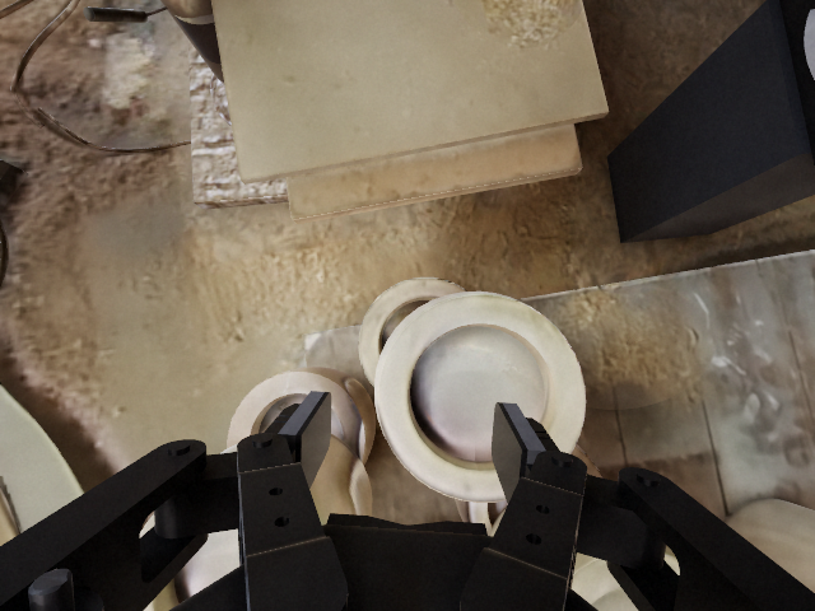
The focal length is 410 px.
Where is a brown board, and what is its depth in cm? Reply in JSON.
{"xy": [555, 144], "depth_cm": 35.6}
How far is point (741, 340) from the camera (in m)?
0.512
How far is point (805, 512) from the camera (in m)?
0.441
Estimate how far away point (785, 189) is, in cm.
43.8
